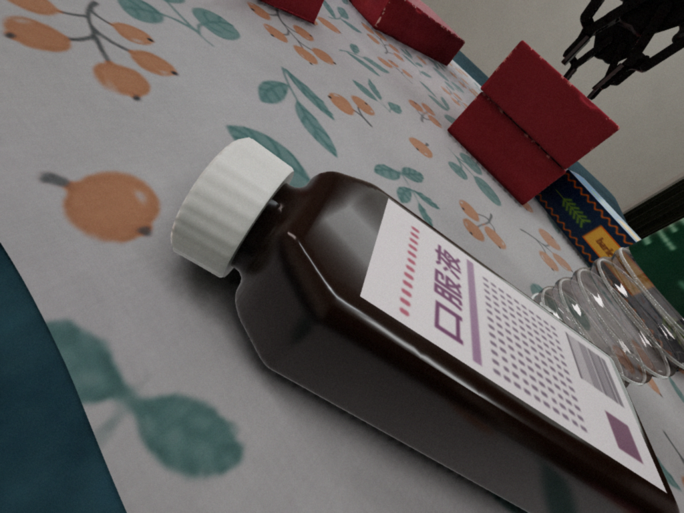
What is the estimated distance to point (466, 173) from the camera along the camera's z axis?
29.9 cm

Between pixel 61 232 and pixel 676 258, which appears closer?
pixel 61 232

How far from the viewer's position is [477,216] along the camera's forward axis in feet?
0.829

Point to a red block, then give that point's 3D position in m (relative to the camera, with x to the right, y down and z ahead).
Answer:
[505,138], at (0.164, -0.118, 0.319)

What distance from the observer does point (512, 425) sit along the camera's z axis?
77 millimetres

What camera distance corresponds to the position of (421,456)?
102 millimetres

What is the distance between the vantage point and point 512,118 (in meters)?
0.307

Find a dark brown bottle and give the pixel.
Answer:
(560, 435)

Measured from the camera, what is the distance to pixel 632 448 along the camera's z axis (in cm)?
9.5

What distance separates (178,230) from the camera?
77mm

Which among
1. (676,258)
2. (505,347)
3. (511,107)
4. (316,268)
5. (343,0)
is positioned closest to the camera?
(316,268)

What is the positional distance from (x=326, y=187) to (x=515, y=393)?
0.073 m

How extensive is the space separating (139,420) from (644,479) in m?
0.133

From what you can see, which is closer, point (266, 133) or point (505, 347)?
point (505, 347)

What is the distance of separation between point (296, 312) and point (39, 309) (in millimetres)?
60

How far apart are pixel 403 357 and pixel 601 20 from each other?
0.595 meters

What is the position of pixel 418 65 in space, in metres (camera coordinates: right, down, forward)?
(0.116, -0.290, 0.483)

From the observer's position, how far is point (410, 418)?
8.5cm

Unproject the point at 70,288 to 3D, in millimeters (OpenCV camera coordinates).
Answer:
(-67, 8, 79)
